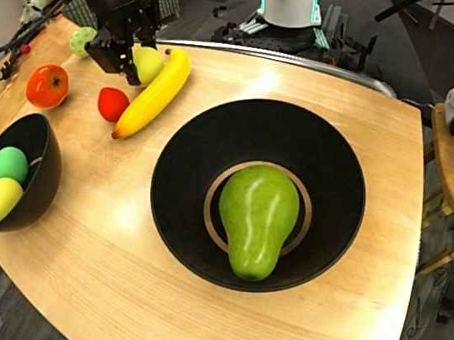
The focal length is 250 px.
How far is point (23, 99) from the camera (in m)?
0.587
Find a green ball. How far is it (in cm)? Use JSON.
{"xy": [7, 163], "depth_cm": 22.0}
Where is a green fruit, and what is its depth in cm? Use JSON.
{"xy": [264, 213], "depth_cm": 16.8}
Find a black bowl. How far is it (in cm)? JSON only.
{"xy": [176, 220], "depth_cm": 20.6}
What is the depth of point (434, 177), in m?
1.245
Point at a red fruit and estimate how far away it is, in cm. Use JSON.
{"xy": [43, 80], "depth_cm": 27.0}
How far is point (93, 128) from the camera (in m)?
0.300
